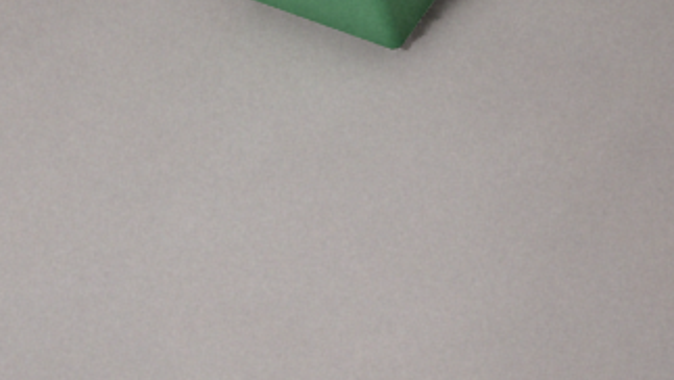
Input: Which is the closer of the two, the spot at pixel x=49, y=195 or the spot at pixel x=622, y=211?
Output: The spot at pixel x=622, y=211
Input: Please tell me the depth of the spot at pixel x=241, y=59 as seen from the camera. (in m)
Output: About 0.178 m
Input: How far is the spot at pixel x=608, y=136 from where the picture was taken in m?
Output: About 0.141 m
Input: Give me the depth of the spot at pixel x=165, y=216. (in m)
Output: About 0.162 m
